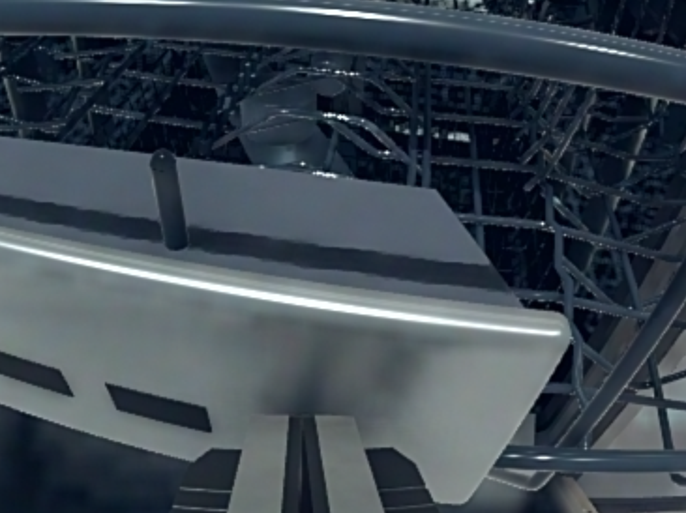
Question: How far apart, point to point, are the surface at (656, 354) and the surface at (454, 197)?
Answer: 429 mm

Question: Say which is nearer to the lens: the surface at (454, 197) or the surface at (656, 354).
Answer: the surface at (656, 354)

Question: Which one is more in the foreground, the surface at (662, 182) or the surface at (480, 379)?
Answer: the surface at (480, 379)

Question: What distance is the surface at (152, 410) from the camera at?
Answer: 82 mm

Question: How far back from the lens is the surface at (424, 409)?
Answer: 71 mm

